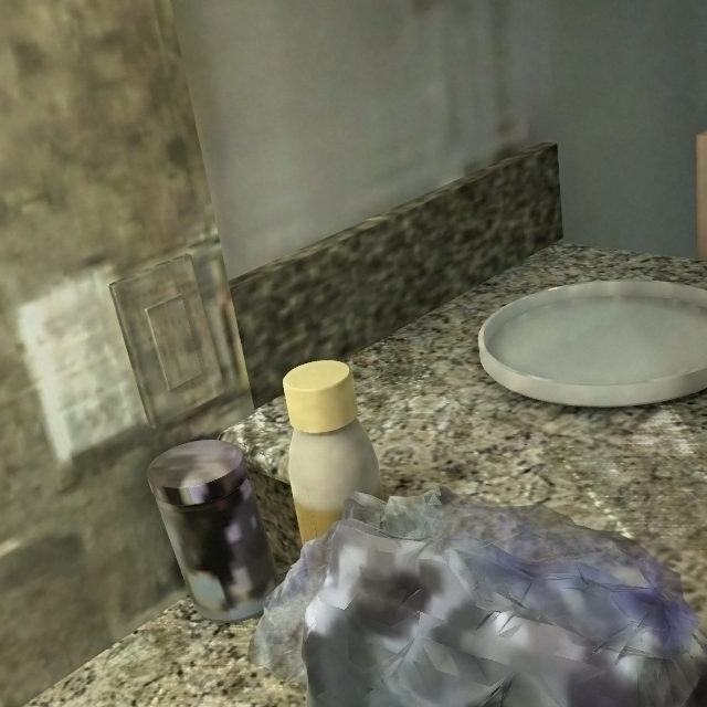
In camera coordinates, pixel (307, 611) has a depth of 0.585 metres.
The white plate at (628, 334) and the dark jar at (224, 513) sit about 0.362 metres from each other.
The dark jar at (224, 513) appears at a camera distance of 0.722 metres.
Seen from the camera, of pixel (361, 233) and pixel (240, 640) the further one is pixel (361, 233).
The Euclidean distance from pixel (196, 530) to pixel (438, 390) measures 0.221 metres.
